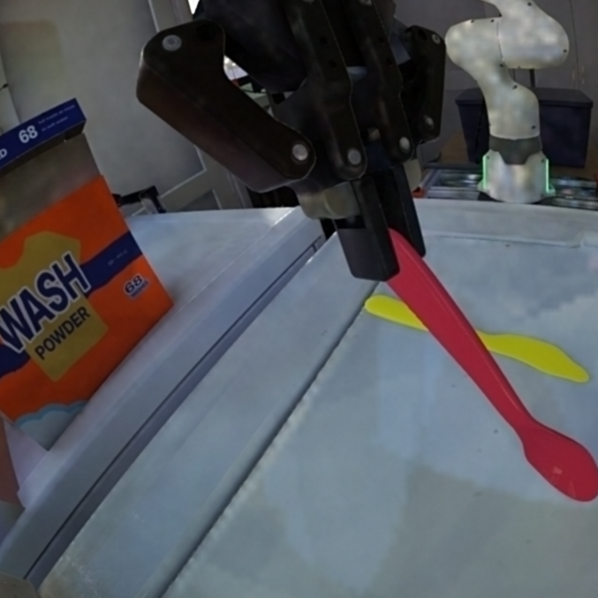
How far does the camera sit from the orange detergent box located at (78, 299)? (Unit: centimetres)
27.0 cm
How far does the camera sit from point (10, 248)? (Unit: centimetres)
20.8 cm
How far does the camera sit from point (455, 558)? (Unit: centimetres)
10.3 cm
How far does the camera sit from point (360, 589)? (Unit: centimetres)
10.8 cm
